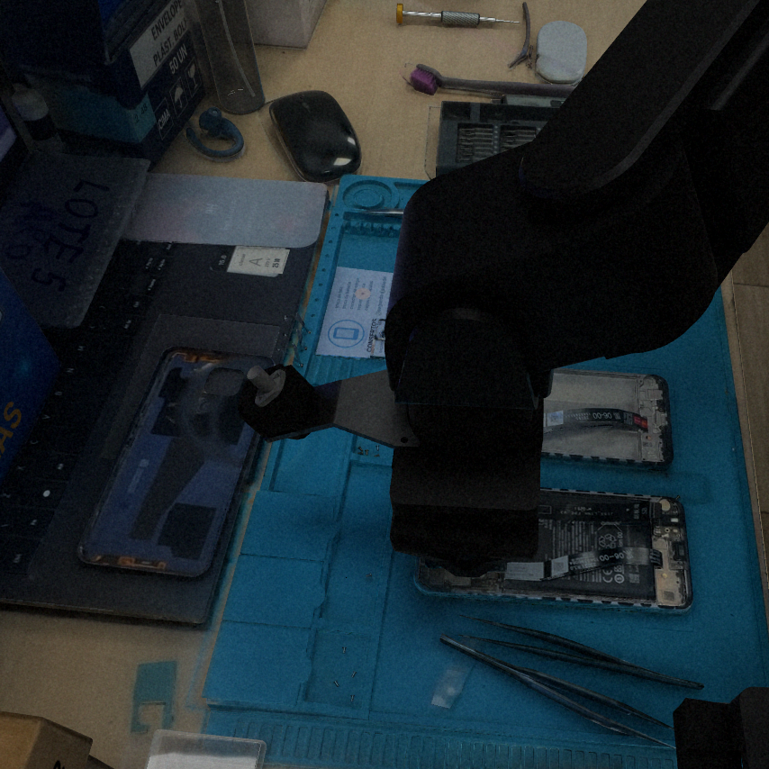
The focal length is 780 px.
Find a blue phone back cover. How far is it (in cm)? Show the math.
Location: (191, 498)
Opposite edges: (122, 441), (238, 479)
Span in pixels = √((238 − 122)² + (479 − 441)²) = 122 px
Physical span ≈ 7.8 cm
Depth = focal length × physical span ÷ span in pixels = 780 × 7.8 ÷ 122 = 49.9 cm
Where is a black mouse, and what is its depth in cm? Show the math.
Location: (326, 139)
Opposite edges: (285, 151), (348, 119)
Span in pixels = √((348 − 285)² + (151 − 119)²) = 71 px
Physical span ≈ 6.0 cm
Depth = focal length × physical span ÷ span in pixels = 780 × 6.0 ÷ 71 = 65.9 cm
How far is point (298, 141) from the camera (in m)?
0.633
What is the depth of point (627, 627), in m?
0.440
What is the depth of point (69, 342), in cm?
52.4
